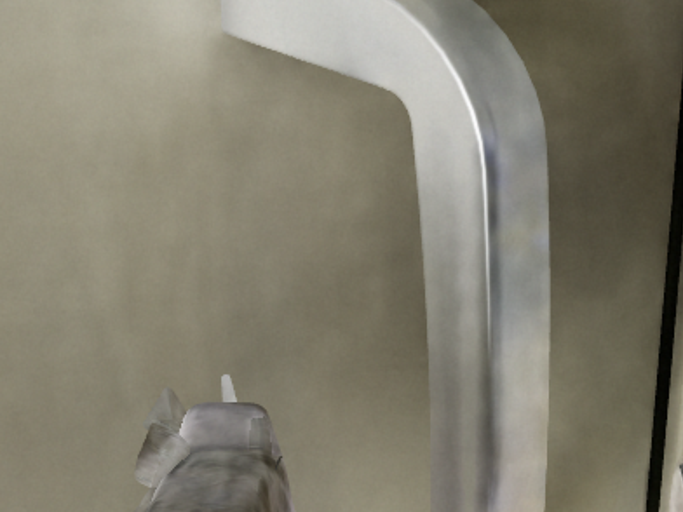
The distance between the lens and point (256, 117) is 4.4 inches.
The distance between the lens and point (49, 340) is 3.9 inches.
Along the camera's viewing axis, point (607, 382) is 7.2 inches out.
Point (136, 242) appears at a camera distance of 4.1 inches.
